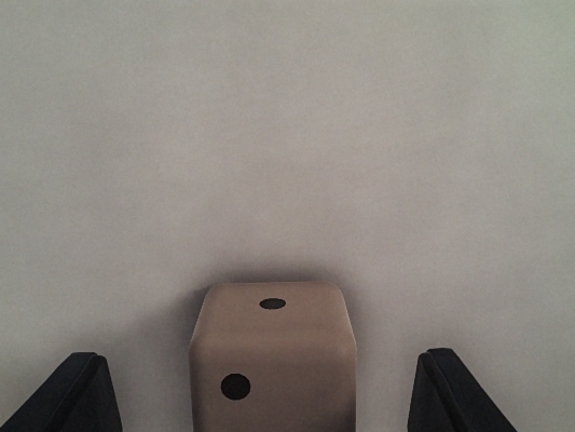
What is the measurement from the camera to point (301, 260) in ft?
0.41

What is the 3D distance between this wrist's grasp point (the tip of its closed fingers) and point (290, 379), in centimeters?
1.2

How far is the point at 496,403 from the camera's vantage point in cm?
13.4

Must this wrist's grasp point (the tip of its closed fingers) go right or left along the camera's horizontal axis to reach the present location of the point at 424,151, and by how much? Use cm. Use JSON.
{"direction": "right", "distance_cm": 3.3}

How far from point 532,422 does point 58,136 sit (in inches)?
4.97

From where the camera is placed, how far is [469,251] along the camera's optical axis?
0.12 meters

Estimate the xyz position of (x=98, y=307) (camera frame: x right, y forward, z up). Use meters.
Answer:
(-0.042, 0.126, -0.020)

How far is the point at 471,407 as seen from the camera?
0.09 metres

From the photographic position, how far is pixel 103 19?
0.11 m

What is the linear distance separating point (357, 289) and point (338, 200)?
2.1 cm

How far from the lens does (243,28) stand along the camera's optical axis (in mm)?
112

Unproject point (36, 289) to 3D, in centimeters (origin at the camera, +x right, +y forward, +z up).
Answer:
(-5.5, 12.5, -1.6)

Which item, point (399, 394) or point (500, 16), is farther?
point (399, 394)

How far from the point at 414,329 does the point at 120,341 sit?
0.07m

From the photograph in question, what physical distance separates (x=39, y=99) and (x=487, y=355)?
112 mm

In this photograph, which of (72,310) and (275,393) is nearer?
(275,393)

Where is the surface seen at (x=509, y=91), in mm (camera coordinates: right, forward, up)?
(46, 115, 26)

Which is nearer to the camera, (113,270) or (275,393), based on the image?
(275,393)

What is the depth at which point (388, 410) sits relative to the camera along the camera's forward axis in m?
0.13

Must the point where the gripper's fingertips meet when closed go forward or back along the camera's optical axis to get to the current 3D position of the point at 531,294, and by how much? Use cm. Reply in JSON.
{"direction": "forward", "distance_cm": 2.1}

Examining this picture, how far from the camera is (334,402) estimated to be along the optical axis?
99 mm

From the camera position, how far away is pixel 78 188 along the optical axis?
0.12 metres

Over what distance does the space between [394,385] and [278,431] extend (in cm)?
4.2

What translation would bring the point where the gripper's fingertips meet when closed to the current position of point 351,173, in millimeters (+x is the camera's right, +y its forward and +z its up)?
(18, 13, 43)

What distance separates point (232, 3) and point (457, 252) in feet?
0.23
